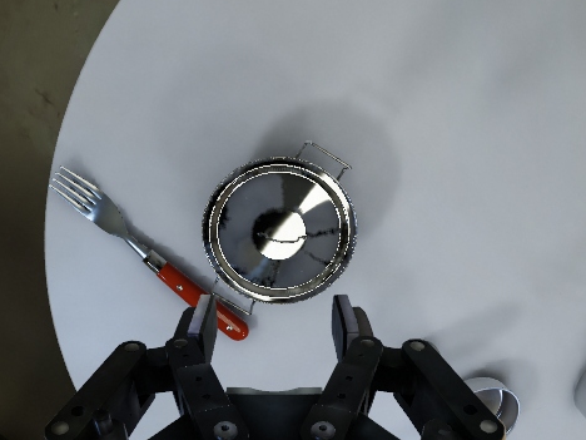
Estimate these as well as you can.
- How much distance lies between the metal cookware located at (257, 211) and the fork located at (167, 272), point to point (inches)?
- about 3.7 inches
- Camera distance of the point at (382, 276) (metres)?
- about 0.334 metres
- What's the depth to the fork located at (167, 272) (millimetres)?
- about 314 millimetres
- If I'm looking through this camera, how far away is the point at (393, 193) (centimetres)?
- about 31.5 centimetres
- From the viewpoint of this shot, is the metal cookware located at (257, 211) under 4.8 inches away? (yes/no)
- no
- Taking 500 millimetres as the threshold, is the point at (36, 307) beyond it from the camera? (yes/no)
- yes
